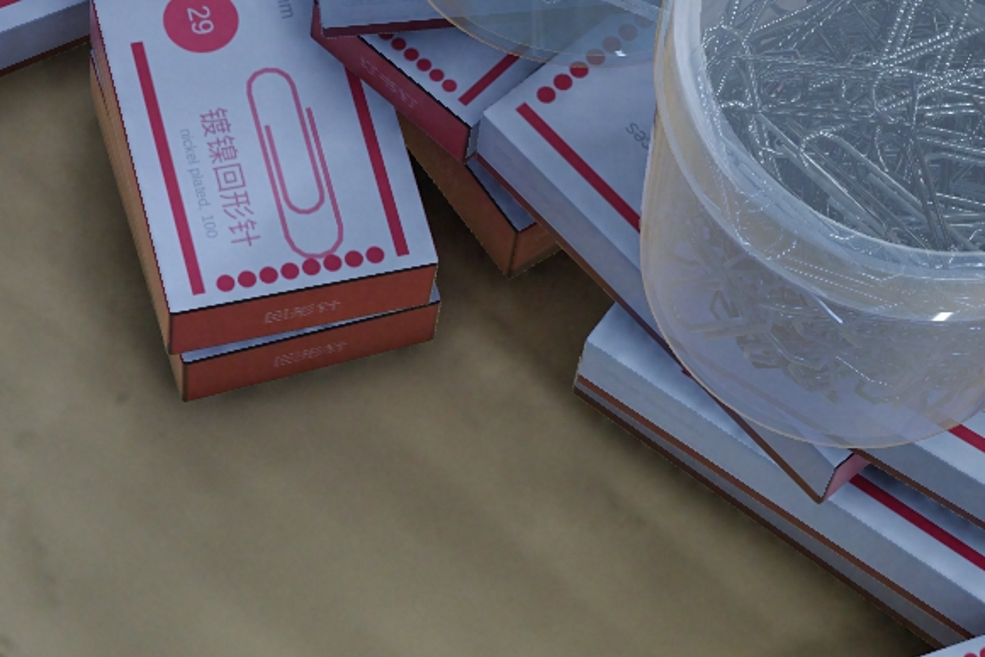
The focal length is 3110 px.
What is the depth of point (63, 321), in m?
0.451
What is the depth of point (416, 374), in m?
0.450
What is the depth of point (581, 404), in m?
0.448
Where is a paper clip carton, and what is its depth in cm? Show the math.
Location: (216, 133)
Edges: (126, 184), (397, 118)
Size in pixels = √((397 - 126)² + (184 - 118)²) = 279 px
Physical size ≈ 3.9 cm
Depth = focal length · physical size / size in pixels = 3110 · 3.9 / 279 = 43.5 cm
